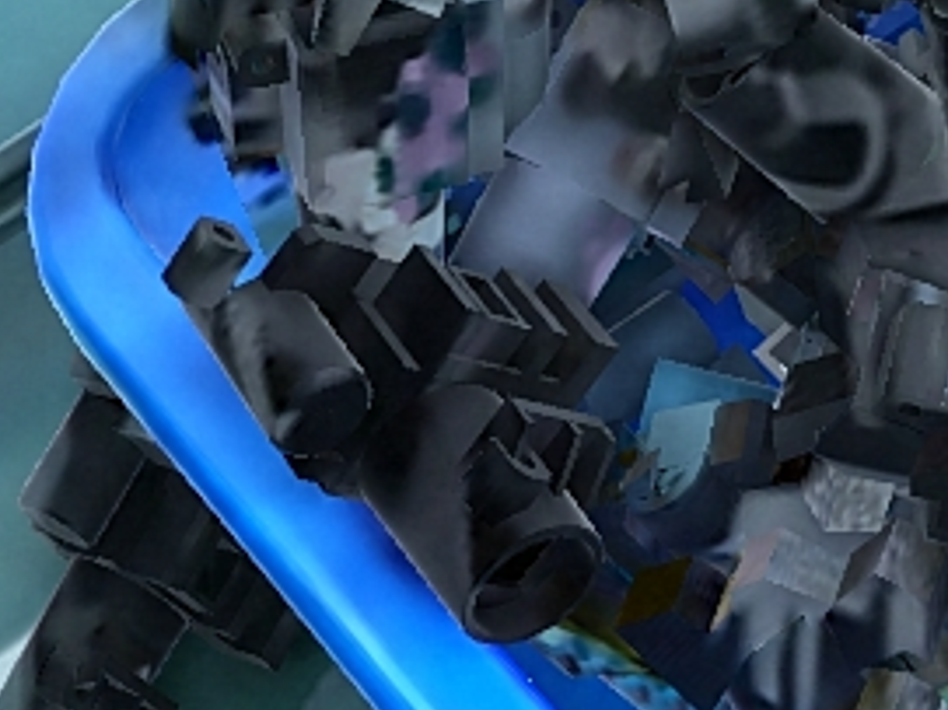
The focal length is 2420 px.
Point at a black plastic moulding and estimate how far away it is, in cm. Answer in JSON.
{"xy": [467, 466], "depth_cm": 38.0}
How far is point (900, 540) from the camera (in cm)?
39.0
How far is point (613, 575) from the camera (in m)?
0.399
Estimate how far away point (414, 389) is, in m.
0.392
